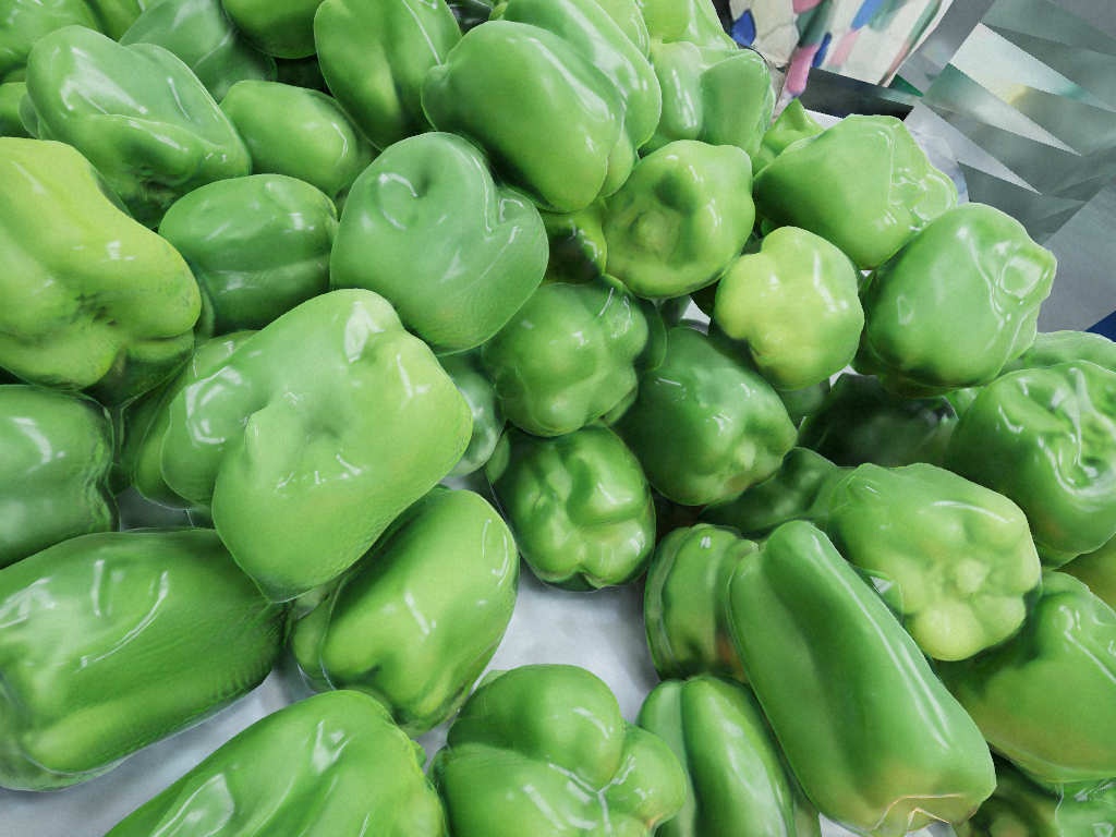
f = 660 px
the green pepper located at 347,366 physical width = 9 cm.
